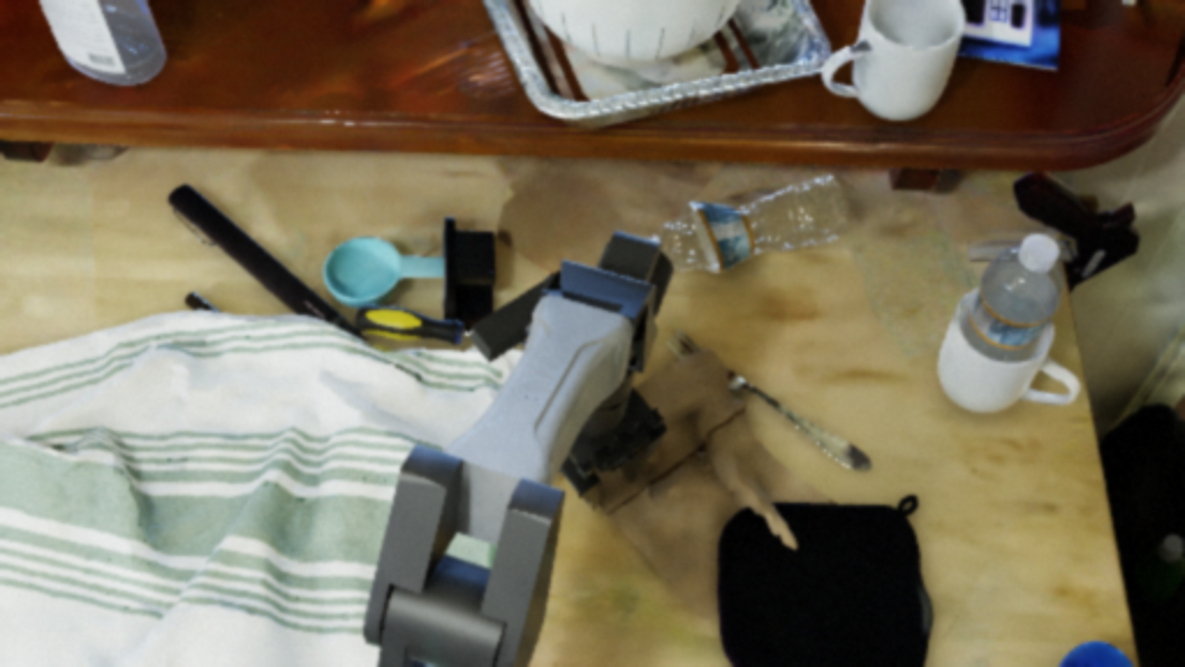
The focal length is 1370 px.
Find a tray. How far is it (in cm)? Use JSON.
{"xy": [783, 38], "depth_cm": 120.4}
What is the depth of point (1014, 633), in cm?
110.7
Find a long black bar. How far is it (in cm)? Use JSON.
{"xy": [299, 290], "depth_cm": 126.9}
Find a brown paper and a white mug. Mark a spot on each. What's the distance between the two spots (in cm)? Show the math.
Brown paper: at (693, 399), depth ≈ 120.2 cm
White mug: at (915, 63), depth ≈ 111.7 cm
Difference in the image plane ≈ 32.8 cm
Depth difference = 120.2 - 111.7 = 8.5 cm
Distance = sqrt(difference in the image plane^2 + depth difference^2) = sqrt(32.8^2 + 8.5^2) = 33.9 cm
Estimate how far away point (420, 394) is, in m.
1.21
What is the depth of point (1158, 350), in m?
1.78
